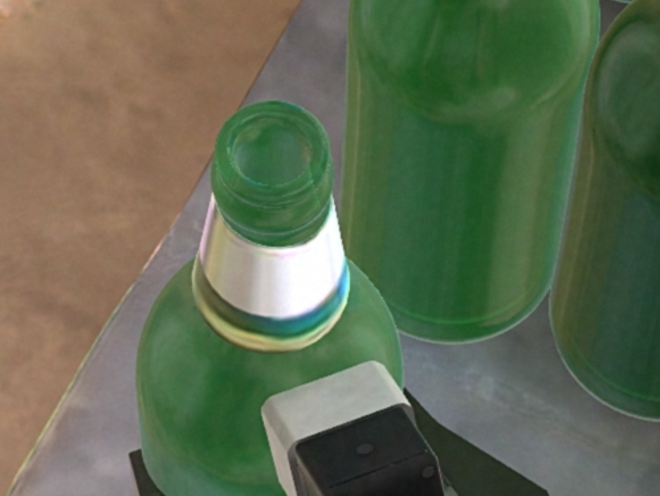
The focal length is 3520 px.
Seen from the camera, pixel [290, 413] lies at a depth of 33.6 inches.
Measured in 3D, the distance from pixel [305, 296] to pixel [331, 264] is 0.4 inches.
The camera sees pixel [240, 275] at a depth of 32.9 inches.
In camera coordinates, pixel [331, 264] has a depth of 33.3 inches.
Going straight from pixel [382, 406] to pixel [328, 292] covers 1.2 inches.
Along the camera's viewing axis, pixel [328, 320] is 33.9 inches out.
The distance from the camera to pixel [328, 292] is 33.6 inches.
